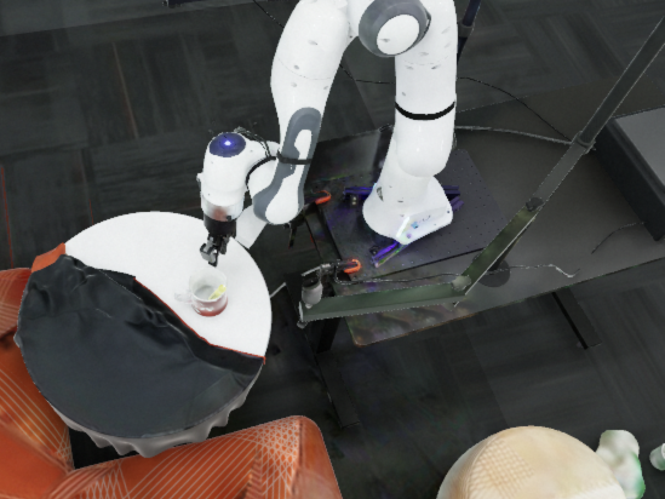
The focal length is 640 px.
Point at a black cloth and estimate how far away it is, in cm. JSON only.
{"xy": [137, 378], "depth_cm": 148.2}
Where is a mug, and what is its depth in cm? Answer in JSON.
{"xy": [207, 285], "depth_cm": 160.5}
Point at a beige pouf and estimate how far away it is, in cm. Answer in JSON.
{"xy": [534, 482], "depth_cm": 169.5}
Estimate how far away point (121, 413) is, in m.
1.447
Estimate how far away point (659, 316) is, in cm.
245.6
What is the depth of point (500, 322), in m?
2.403
